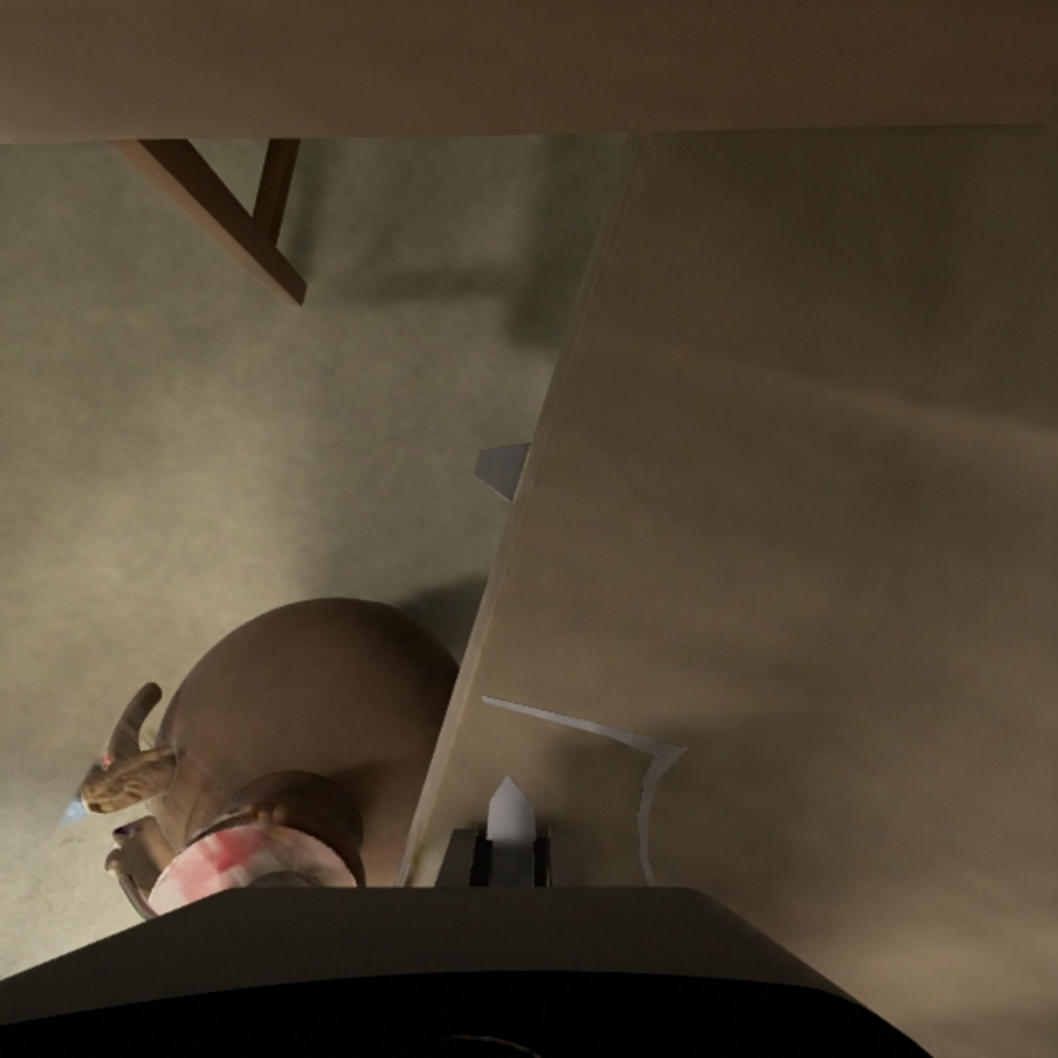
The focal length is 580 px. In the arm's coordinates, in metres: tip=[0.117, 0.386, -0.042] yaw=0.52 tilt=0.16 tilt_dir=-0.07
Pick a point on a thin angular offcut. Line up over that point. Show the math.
Thin angular offcut: pixel (663, 759)
Where the gripper would land: (509, 850)
Error right in the image ~ 0.028 m
Error up in the image ~ 0.016 m
Image right, in the arm's axes = (cos(yaw), sin(yaw)) = (cos(0.52), sin(0.52)) = (0.868, 0.497)
Image up, in the arm's axes = (-sin(yaw), cos(yaw)) = (-0.497, 0.868)
Move = error right * image right + error up * image up = 0.028 * (0.868, 0.497) + 0.016 * (-0.497, 0.868) = (0.016, 0.028) m
New position = tip + move = (0.117, 0.386) + (0.016, 0.028) = (0.133, 0.414) m
Length of the move = sqrt(0.016**2 + 0.028**2) = 0.032 m
Already lined up (within 0.02 m)? 0.032 >= 0.02, so no
